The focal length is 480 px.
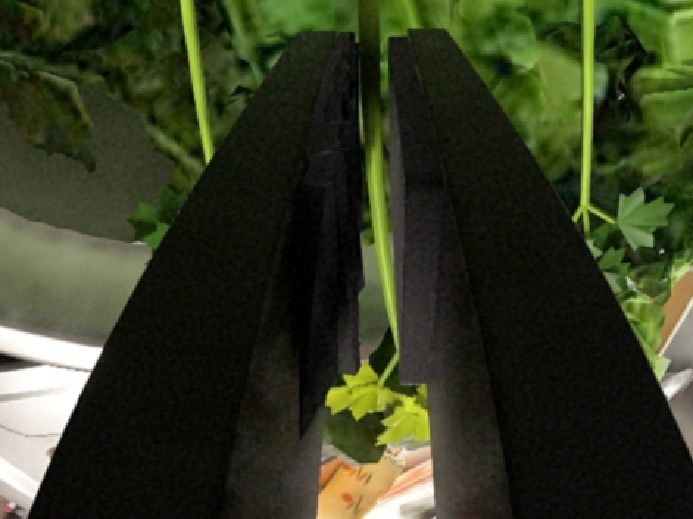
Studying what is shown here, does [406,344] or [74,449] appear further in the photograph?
[406,344]

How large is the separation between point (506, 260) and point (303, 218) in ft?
0.053

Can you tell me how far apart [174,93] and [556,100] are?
0.327 feet

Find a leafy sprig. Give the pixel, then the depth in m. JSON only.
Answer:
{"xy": [405, 422], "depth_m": 0.115}

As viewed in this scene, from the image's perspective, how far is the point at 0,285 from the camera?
127mm

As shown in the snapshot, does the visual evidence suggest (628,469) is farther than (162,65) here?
No

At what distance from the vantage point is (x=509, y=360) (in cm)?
2.2

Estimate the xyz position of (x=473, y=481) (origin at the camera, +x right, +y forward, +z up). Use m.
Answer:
(0.007, 0.024, -0.012)

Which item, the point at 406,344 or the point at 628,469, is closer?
the point at 628,469

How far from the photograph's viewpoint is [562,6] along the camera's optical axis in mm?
91

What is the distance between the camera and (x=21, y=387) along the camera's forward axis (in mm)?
173

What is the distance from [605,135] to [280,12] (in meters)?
0.080

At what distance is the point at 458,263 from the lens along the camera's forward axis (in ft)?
0.099

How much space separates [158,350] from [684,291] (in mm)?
351

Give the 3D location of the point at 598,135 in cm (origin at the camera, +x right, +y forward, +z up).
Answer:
(5.9, 10.1, 2.8)

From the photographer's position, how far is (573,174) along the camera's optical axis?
10.7cm

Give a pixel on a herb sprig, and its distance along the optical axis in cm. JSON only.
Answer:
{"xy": [640, 231], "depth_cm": 10.8}

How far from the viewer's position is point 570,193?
0.111m

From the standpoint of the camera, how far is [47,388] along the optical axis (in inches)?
6.92
